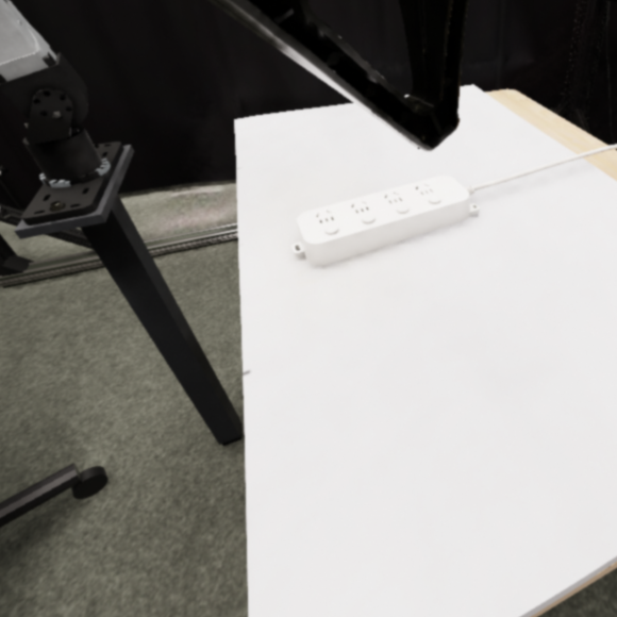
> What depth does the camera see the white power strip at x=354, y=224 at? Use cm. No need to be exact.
About 46 cm.
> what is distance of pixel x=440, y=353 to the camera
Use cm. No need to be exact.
About 36 cm.
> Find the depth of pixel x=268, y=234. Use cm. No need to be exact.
About 53 cm.
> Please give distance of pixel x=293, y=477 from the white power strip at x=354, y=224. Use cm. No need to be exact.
About 25 cm.
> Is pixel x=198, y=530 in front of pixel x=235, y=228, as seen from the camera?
Yes.
